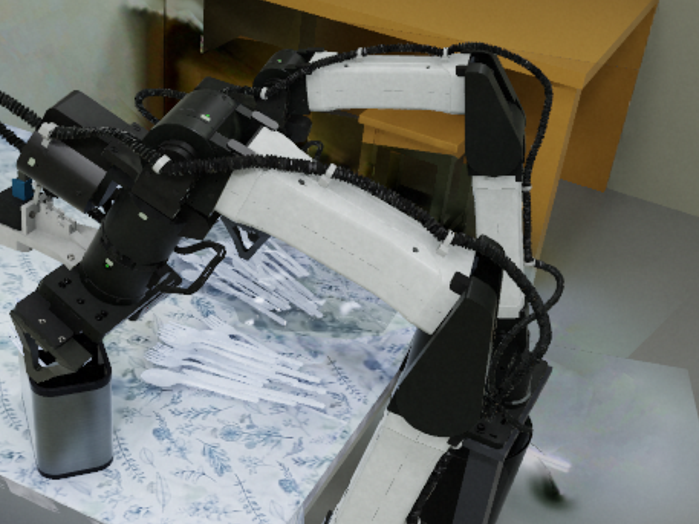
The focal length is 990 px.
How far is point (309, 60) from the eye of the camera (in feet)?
3.69

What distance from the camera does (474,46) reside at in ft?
3.56

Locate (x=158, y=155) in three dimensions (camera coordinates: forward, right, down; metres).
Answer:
(0.655, -0.126, -0.070)

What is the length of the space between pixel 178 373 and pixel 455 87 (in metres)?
0.52

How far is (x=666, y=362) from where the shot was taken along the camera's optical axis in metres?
2.69

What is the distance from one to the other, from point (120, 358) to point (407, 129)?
1558 mm

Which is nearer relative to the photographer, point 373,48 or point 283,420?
point 373,48

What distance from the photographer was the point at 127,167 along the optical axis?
702mm

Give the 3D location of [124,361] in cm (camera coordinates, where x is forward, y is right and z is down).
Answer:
(131.2, -29.6, 13.1)

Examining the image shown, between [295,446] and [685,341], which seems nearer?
[295,446]

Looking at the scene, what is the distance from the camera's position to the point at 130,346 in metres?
1.34

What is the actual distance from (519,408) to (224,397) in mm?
382

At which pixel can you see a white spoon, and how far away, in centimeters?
[156,375], 128.8 centimeters

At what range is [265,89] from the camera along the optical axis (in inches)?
43.02

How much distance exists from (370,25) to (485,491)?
5.113 feet

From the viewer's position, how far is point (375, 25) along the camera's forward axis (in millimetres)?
2605

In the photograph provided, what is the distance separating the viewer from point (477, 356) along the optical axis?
0.69 m

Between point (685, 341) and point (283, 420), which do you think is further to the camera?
point (685, 341)
